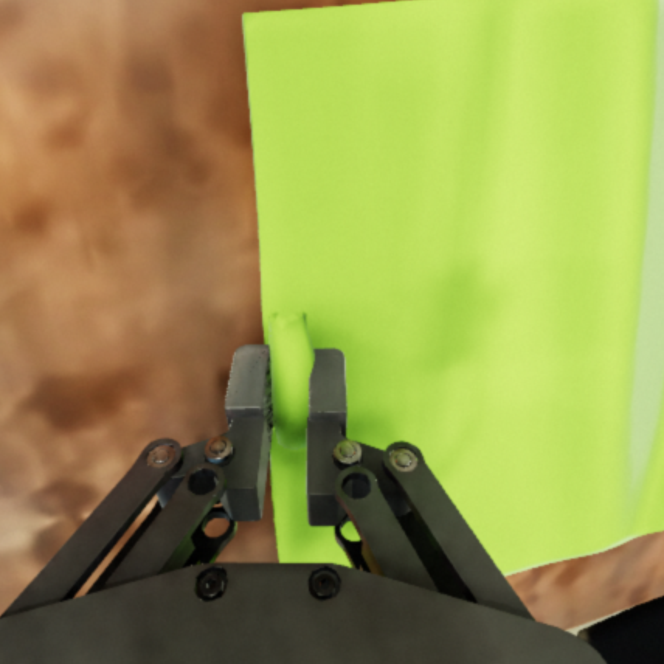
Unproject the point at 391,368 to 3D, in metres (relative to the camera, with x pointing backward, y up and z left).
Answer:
(-0.129, -0.009, -0.015)

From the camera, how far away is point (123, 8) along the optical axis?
3.43 inches

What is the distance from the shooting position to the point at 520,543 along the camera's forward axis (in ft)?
0.575

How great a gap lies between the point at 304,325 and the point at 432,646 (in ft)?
0.211

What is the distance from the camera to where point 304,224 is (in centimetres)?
10.8

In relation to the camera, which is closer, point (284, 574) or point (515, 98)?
point (284, 574)

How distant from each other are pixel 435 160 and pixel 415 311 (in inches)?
1.41

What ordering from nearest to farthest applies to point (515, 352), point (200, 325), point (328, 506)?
point (328, 506)
point (200, 325)
point (515, 352)

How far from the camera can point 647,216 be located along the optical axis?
0.128 meters

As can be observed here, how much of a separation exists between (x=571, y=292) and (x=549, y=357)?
20 millimetres

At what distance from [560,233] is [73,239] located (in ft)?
0.372

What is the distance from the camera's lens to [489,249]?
4.89 inches

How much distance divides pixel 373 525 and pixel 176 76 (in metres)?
0.089

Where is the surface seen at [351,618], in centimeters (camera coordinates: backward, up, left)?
(-7.0, -3.9, -0.3)

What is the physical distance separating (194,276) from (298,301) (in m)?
0.024

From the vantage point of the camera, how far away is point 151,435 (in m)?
0.123

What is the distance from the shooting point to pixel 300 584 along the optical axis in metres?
0.073

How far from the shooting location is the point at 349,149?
0.344 ft

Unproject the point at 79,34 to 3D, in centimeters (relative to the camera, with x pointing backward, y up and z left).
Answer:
(-8.7, 5.3, 4.5)

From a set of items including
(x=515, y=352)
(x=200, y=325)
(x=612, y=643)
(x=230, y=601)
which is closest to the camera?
(x=230, y=601)

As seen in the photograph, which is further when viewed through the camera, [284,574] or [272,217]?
[272,217]

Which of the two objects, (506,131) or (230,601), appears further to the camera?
(506,131)

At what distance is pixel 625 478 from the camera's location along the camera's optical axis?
0.173 metres
